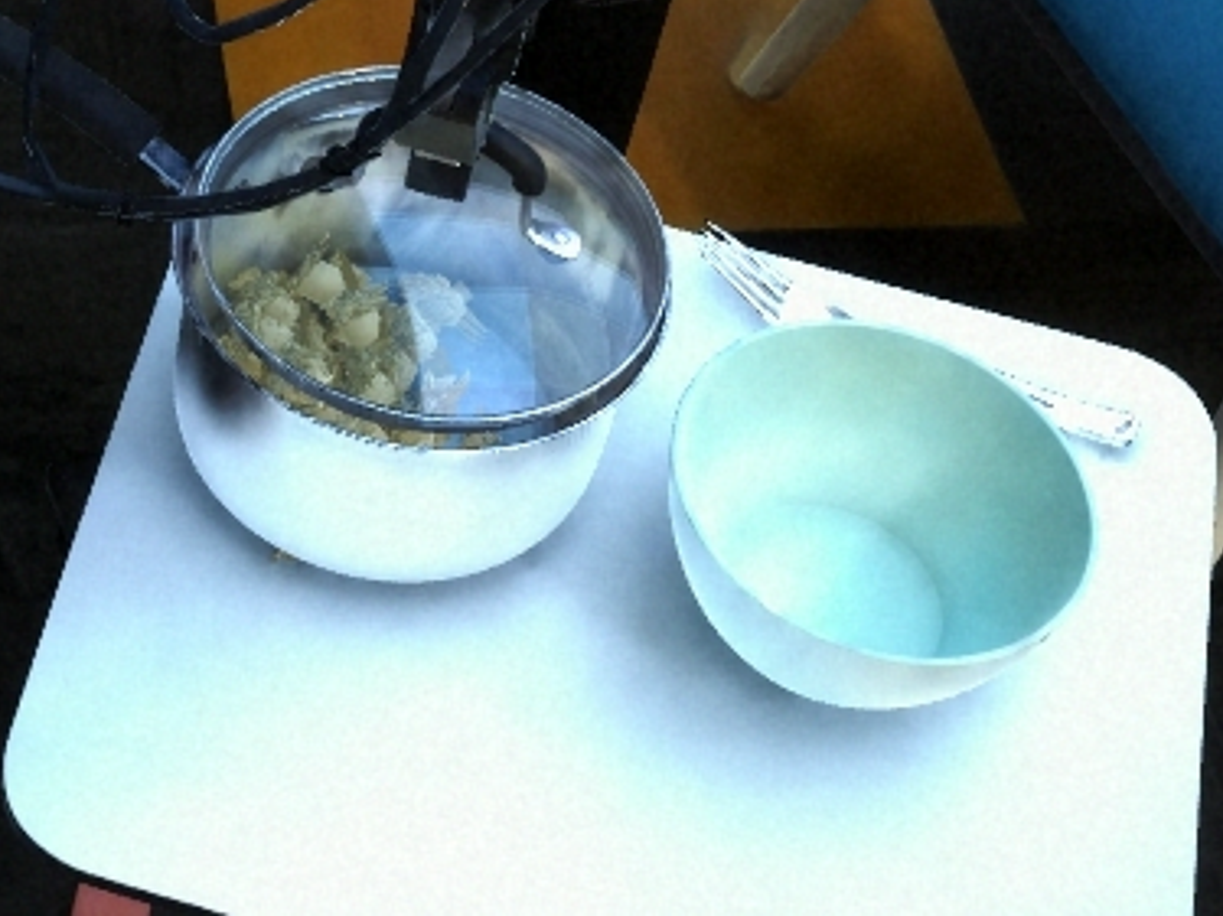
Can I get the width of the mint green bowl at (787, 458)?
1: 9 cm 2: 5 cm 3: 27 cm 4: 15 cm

4

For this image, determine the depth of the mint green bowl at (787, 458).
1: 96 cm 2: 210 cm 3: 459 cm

1

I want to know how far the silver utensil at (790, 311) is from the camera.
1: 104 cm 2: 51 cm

1

